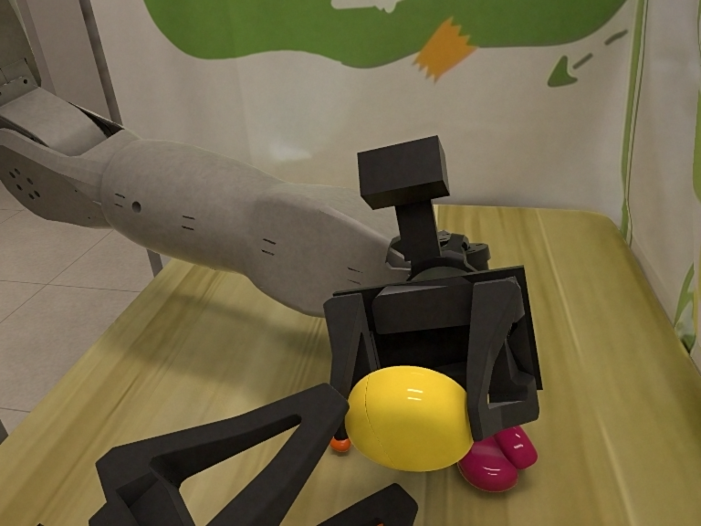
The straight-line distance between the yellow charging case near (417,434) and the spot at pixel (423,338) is 3.9 inches.
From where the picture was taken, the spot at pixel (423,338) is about 11.1 inches away.
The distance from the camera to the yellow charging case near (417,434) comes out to 7.4 inches.
